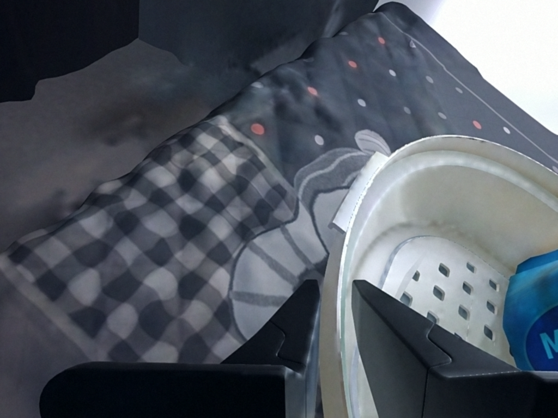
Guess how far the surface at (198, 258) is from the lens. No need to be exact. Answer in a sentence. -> In this image, the depth of the surface at (198, 258) is roughly 16 centimeters.
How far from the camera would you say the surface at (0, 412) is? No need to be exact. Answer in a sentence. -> The camera sees the surface at (0, 412) at a depth of 11 centimeters.
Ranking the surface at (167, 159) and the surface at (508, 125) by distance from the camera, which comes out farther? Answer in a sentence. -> Given the surface at (167, 159) and the surface at (508, 125), the farther one from the lens is the surface at (508, 125).
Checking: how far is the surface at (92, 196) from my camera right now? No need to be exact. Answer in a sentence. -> The surface at (92, 196) lies at roughly 16 centimeters from the camera.
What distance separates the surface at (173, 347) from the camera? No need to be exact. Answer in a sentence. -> The surface at (173, 347) is at a depth of 14 centimeters.
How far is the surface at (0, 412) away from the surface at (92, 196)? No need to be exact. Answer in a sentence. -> Measured in 3D, the distance from the surface at (0, 412) to the surface at (92, 196) is 9 centimeters.
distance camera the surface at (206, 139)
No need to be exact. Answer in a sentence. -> The camera is separated from the surface at (206, 139) by 19 centimeters.
